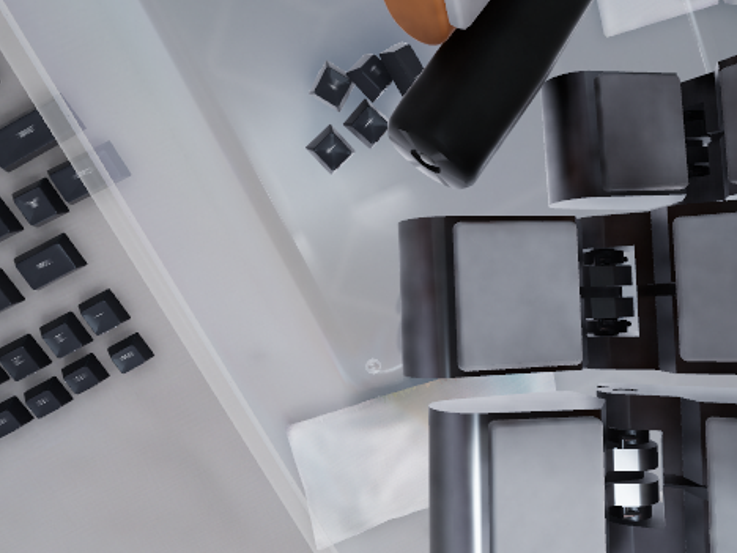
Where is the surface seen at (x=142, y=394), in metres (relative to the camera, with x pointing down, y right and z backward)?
(0.060, -0.113, -0.302)

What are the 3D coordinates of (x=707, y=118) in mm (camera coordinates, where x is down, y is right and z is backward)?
(-38, 83, -128)

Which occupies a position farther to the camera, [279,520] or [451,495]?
[279,520]

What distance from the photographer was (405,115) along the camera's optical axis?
112 millimetres

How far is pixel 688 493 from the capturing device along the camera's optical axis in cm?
9.6

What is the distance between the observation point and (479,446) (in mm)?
93

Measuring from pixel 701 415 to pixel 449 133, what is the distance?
2.70 inches

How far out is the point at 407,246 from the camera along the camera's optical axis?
4.03 inches

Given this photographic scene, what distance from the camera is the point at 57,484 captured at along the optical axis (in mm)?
309

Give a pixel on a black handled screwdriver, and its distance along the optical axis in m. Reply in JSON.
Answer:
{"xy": [459, 82], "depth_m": 0.108}

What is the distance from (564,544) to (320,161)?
0.702 ft

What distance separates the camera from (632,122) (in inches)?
4.71

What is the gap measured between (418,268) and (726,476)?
6.3cm

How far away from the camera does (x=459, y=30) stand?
0.11m

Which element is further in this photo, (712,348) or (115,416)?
(115,416)

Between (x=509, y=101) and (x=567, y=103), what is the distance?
0.068 feet

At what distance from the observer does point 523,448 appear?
0.09 m

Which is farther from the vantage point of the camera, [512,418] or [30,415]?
[30,415]
